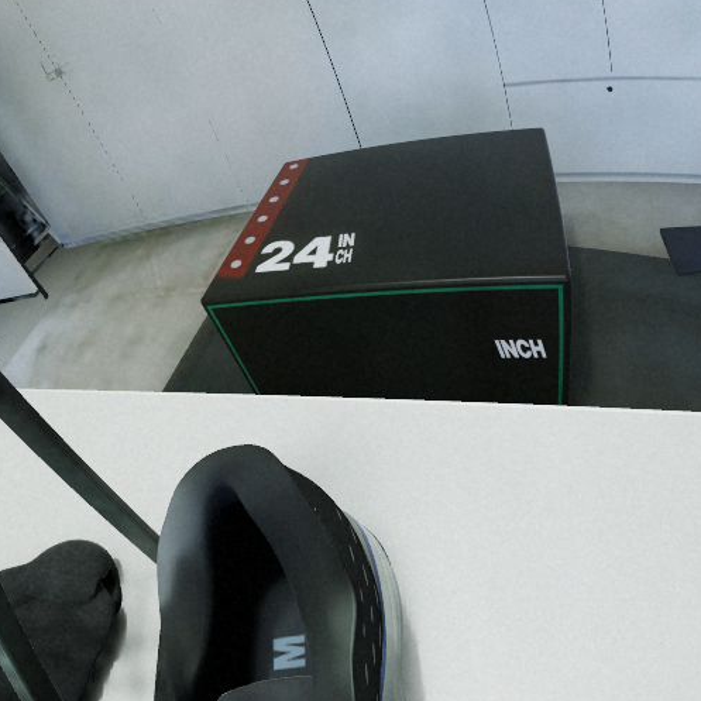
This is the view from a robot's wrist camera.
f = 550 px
1. What's the length of the vector from the point at (279, 182) to the point at (185, 422)? Give it in cm.
122.5
2. Along the viewing direction, how far away is the point at (185, 422)? Give it in cm.
36.0
3. Camera-to-point at (521, 178) range? Give it in cm.
115.3
4. Does the point at (425, 683) or the point at (279, 182) sit farther from the camera?
point at (279, 182)
5. closer one? the point at (353, 261) / the point at (133, 402)
point at (133, 402)
6. At what distance from the camera does the point at (113, 388) appear? Give it in cm.
183.6
7. Length of the straight line joining the point at (353, 261) and the point at (521, 178)? Give it in cm.
43.6
